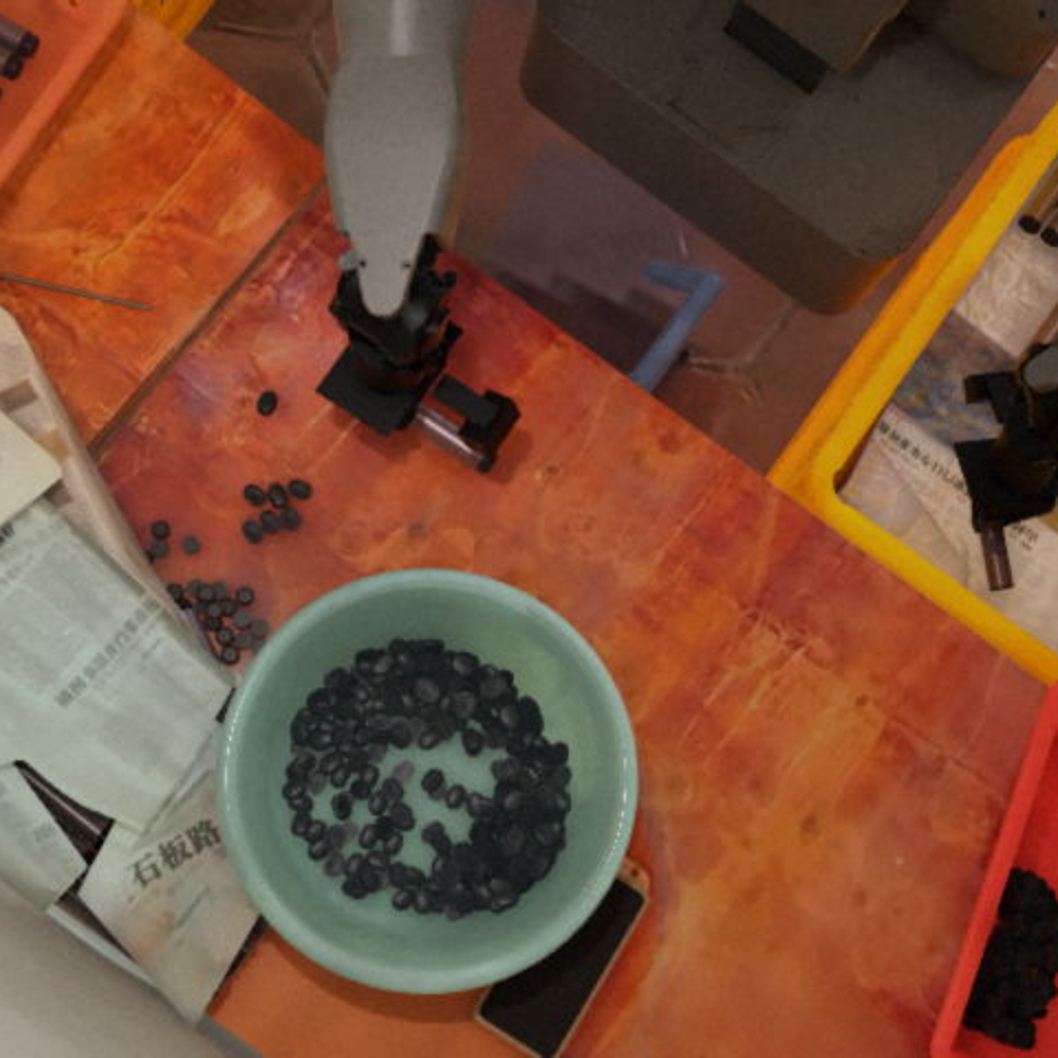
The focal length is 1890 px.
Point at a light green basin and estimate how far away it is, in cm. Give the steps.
Pixel: (419, 957)
Endpoints: (426, 568), (426, 994)
Size in the image = 994 − 568 = 426 px
Physical size ≈ 30.8 cm
Depth = focal length × physical size / size in the image = 1890 × 30.8 / 426 = 136.6 cm
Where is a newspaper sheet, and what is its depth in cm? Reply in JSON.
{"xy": [100, 706], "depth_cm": 139.2}
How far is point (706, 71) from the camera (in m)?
2.086
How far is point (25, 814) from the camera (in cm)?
136.8
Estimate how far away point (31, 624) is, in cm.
140.5
